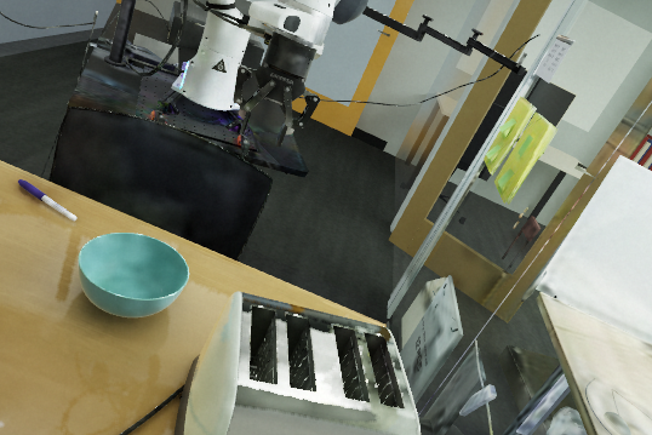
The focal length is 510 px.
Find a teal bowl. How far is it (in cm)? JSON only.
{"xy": [107, 268], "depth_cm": 87.5}
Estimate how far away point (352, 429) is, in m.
0.600
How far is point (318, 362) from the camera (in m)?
0.654
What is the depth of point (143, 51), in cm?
156.4
